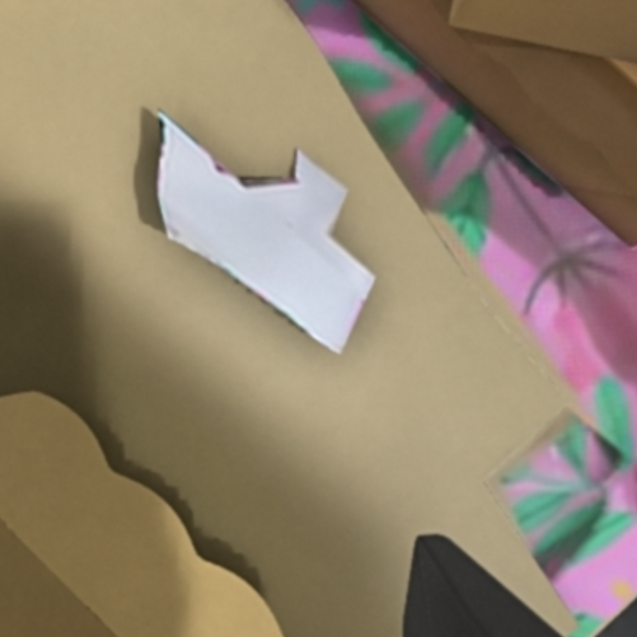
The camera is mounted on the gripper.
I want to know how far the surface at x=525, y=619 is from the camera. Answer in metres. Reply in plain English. 0.088 m.
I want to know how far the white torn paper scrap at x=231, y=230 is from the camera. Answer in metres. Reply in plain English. 0.262 m.
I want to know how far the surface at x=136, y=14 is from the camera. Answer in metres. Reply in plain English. 0.286 m.
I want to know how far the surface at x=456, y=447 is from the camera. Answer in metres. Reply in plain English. 0.278 m.
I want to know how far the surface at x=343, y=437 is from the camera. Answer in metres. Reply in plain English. 0.277 m.
